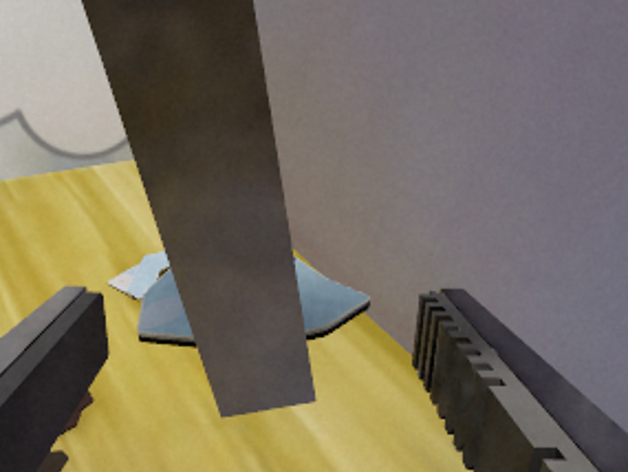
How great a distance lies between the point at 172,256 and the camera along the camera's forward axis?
2.30 inches

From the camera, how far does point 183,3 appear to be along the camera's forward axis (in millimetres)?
47

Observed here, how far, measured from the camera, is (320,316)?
85 mm

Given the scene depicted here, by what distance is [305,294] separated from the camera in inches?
3.54

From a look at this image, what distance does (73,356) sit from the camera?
0.077 meters

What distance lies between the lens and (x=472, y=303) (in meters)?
0.091

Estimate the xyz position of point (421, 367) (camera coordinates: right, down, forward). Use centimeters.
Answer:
(1.6, 2.1, 9.1)

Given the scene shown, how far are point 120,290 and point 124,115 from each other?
0.364 metres

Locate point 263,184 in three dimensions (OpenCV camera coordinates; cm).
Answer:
(-0.5, -0.4, 5.6)

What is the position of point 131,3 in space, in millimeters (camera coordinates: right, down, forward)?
(-14, -17, 47)

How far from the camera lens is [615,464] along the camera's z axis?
0.050 metres

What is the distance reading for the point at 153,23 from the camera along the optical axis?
0.048 m

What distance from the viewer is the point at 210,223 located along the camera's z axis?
0.188 ft
